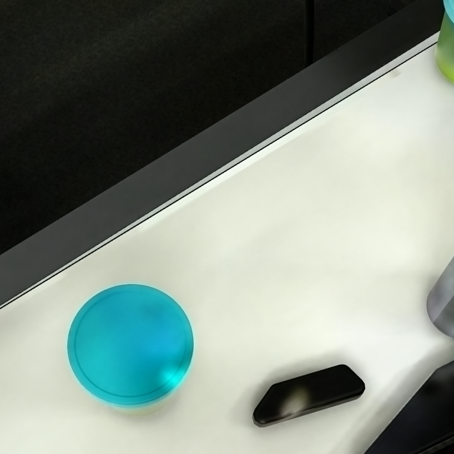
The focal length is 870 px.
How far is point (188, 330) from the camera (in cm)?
49.6
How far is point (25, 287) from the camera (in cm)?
75.8
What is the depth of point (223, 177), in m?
0.620
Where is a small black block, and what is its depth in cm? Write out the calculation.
Position in the image: (312, 389)
Edge pixels: (254, 410), (360, 377)
Size in pixels = √((360 − 254)² + (410 − 377)²) = 111 px
Actual size ≈ 7.0 cm
Depth = focal length × actual size ÷ size in pixels = 870 × 7.0 ÷ 111 = 54.9 cm
